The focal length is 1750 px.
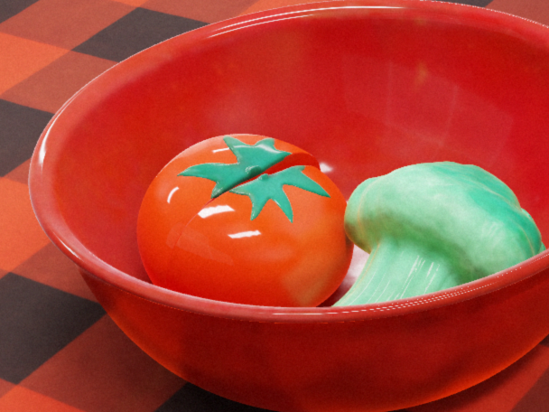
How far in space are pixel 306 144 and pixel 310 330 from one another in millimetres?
139

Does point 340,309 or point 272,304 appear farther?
point 272,304

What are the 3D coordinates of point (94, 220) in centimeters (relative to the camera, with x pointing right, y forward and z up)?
(-4.9, 47.8, -0.4)

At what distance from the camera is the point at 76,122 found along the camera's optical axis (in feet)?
1.577

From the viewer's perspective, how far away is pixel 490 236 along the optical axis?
1.413ft

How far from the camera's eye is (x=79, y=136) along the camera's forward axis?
0.481m

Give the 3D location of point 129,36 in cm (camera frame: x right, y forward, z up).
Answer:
(-5.4, 64.5, 6.3)

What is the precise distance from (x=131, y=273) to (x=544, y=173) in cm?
12.0

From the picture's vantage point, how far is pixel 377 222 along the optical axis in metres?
0.446

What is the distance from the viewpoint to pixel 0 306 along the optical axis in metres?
0.504

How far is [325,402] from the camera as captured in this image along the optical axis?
1.380 feet

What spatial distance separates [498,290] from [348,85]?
142 millimetres

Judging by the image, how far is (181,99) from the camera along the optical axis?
20.24 inches

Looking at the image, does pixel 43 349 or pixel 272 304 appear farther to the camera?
pixel 43 349

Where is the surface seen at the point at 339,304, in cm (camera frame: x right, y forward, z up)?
(1.7, 44.4, -2.5)

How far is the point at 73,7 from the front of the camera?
0.671 metres

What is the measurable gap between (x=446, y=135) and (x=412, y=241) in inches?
3.43

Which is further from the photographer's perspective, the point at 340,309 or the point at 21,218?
the point at 21,218

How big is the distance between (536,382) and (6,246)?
0.173 metres

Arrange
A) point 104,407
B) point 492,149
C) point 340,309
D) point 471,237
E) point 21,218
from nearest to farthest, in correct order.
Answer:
1. point 340,309
2. point 471,237
3. point 104,407
4. point 492,149
5. point 21,218

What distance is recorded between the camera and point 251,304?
45.2 cm

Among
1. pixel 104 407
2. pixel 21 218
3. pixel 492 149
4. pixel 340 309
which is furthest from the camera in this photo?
pixel 21 218

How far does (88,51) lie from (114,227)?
0.539 feet
